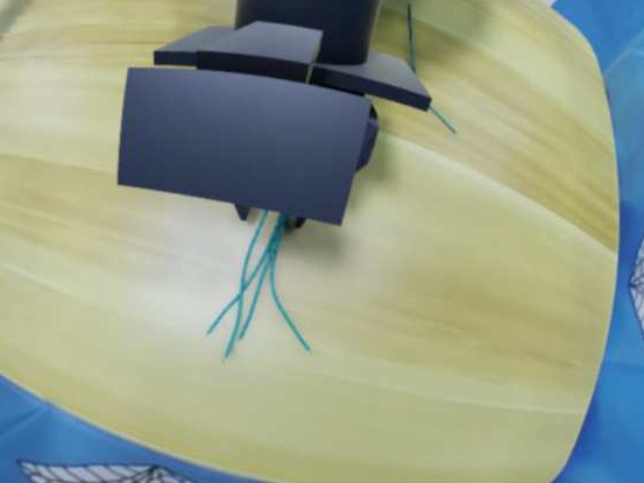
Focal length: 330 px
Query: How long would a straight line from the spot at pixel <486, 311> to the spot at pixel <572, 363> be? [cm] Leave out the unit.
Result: 13.2
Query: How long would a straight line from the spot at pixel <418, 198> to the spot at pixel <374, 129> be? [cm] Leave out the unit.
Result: 11.4
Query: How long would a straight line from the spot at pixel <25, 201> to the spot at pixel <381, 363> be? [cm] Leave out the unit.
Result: 29.1
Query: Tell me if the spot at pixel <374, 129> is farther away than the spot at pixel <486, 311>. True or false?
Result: false
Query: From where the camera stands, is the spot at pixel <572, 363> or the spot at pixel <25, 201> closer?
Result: spot at pixel <25, 201>
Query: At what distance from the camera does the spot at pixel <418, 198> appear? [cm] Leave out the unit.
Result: 22.1
